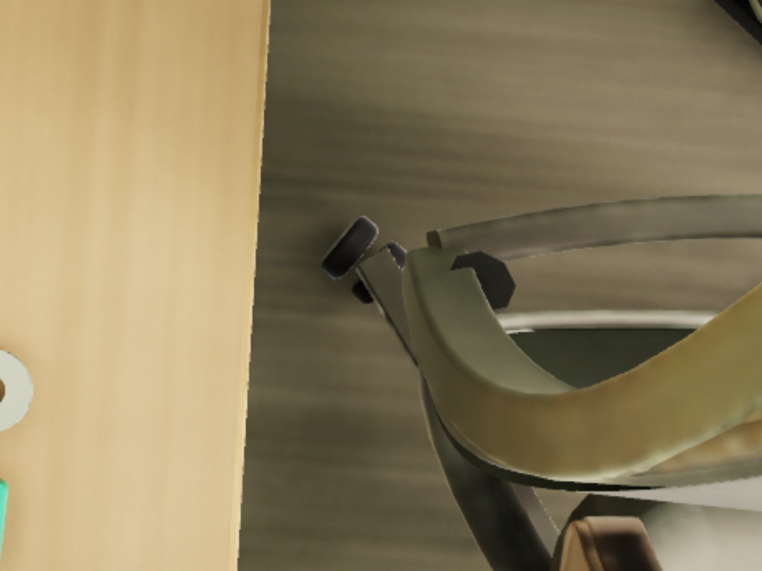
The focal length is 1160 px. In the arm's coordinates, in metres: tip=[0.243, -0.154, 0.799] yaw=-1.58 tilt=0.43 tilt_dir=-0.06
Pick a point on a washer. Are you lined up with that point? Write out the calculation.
Washer: at (19, 380)
Going straight down, the gripper lands at: (241, 323)
Offset right in the picture ≈ -0.054 m
Offset up in the picture ≈ 0.008 m, after correcting for the viewing angle (in raw pixels, the point is below the landing spot)
Picture right, in the arm's axes = (cos(yaw), sin(yaw)) = (cos(-1.58), sin(-1.58)) = (-0.009, -1.000)
Picture up, in the arm's axes = (-sin(yaw), cos(yaw)) = (1.000, -0.009)
Move = offset right × picture right + offset up × picture up = -0.054 × (-0.009, -1.000) + 0.008 × (1.000, -0.009) = (0.008, 0.054) m
Goal = tip + move = (0.243, -0.154) + (0.008, 0.054) = (0.251, -0.100) m
Distance to move = √(0.008² + 0.054²) = 0.055 m
Lined up (within 0.02 m)? 0.055 ≥ 0.02, so no
